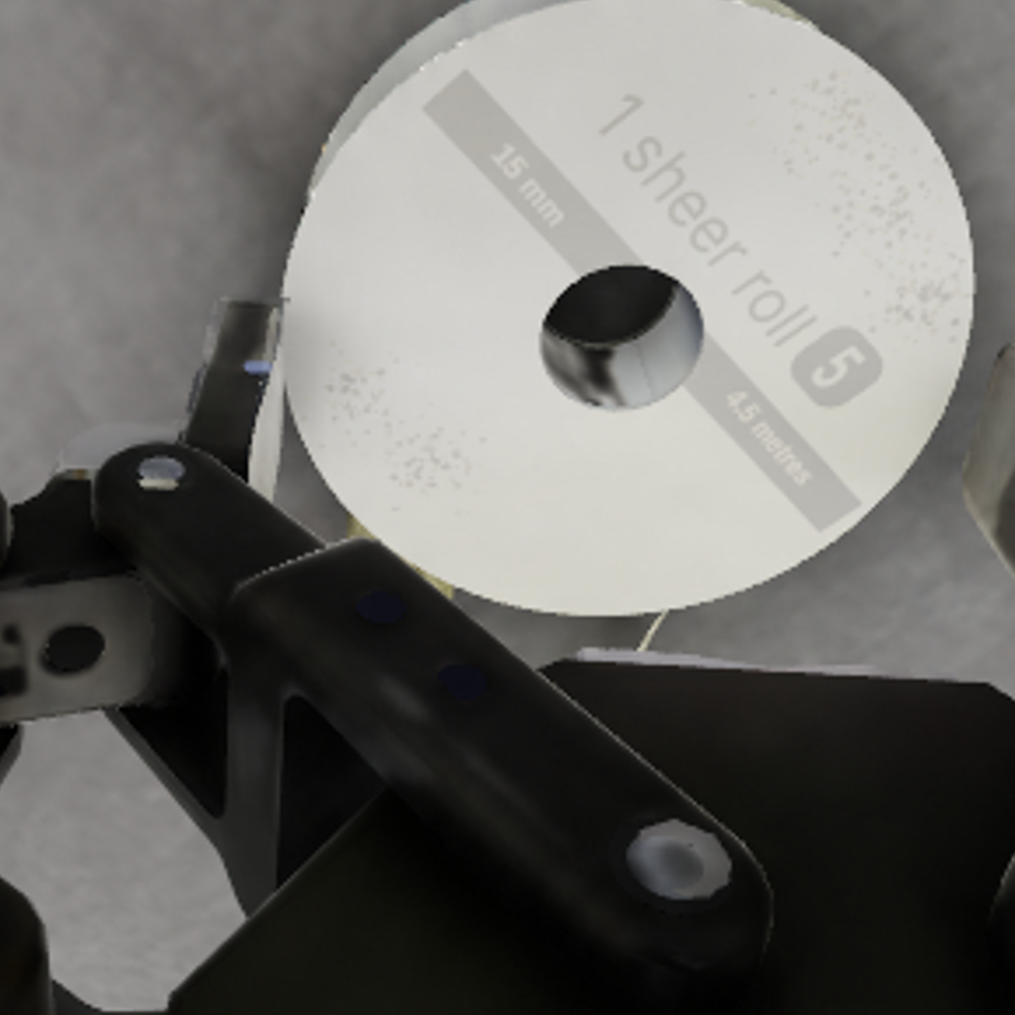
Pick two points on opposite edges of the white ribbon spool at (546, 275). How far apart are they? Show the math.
Real size ≈ 8.1 cm
Edges: (304, 208), (951, 388)
Apparent size = √((951 − 304)² + (388 − 208)²) = 672 px
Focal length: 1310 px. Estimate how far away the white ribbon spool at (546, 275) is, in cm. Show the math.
Depth = focal length × real size / apparent size = 1310 × 8.1 / 672 = 15.8 cm
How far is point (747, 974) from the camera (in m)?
0.071
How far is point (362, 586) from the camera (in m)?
0.094
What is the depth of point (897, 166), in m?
0.147
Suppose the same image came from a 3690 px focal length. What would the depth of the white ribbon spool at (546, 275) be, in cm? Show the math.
Depth = focal length × real size / apparent size = 3690 × 8.1 / 672 = 44.5 cm
